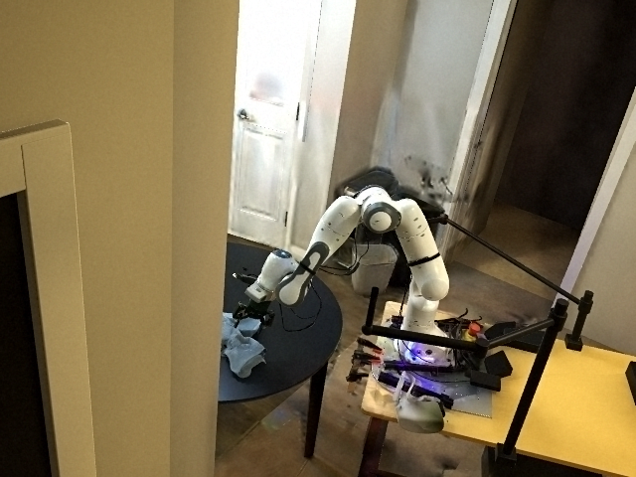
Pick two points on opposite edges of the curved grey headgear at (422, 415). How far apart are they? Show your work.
True size ~ 19.3 cm
Edges: (394, 390), (440, 431)
Size in pixels = sqrt((440 - 394)**2 + (431 - 390)**2) = 62 px
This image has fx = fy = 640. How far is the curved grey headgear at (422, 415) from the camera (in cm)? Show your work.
Depth = focal length * true size / size in pixels = 640 * 19.3 / 62 = 199.2 cm
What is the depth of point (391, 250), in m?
4.145
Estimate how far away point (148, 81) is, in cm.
90.0
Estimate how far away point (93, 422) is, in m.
1.081
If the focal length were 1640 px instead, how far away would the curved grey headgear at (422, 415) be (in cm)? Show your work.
Depth = focal length * true size / size in pixels = 1640 * 19.3 / 62 = 510.5 cm
